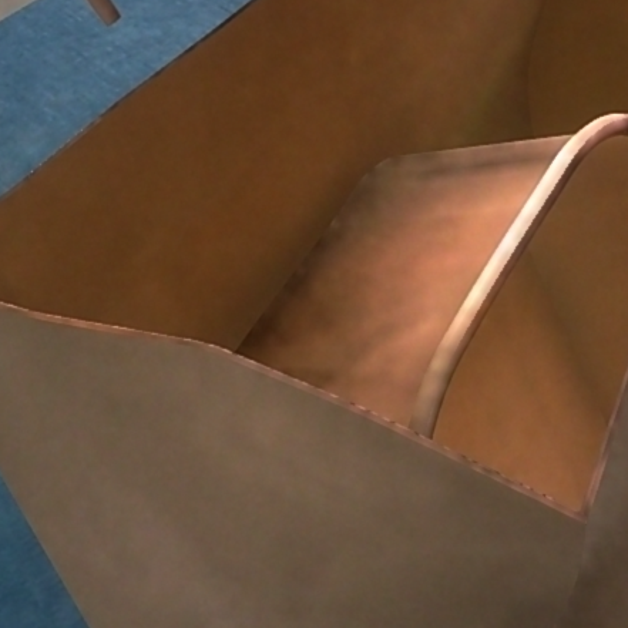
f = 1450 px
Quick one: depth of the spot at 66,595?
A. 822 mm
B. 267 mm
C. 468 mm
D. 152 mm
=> C
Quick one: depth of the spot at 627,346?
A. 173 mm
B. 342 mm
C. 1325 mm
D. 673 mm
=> B
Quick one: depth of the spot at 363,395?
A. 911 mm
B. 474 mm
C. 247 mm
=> C
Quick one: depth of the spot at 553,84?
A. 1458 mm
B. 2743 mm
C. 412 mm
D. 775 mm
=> C
